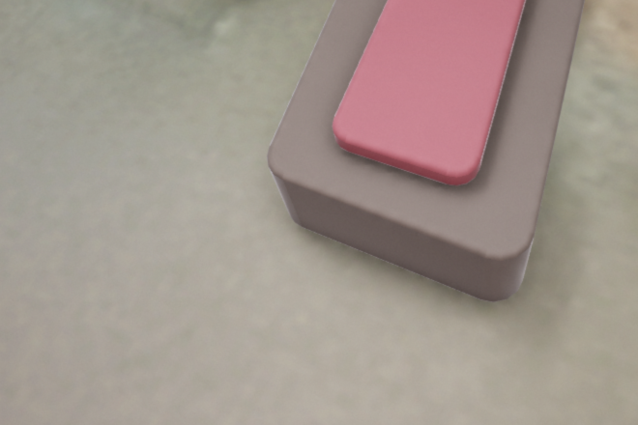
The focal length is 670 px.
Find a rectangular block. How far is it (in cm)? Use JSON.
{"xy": [417, 93], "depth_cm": 28.4}
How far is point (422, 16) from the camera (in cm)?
30.3
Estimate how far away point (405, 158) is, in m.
0.271
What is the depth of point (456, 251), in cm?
26.9
